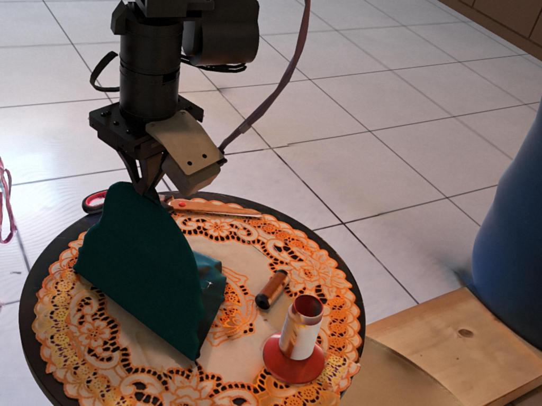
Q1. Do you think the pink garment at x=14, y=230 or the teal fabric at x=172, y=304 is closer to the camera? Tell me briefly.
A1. The teal fabric is the nearer one.

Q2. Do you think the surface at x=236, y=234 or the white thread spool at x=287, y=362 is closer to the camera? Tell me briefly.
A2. The white thread spool at x=287, y=362 is the nearer one.

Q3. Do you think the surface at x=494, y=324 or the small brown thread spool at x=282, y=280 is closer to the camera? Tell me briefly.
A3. The small brown thread spool at x=282, y=280 is the nearer one.

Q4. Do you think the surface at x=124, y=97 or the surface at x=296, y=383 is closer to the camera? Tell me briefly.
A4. The surface at x=124, y=97 is the nearer one.

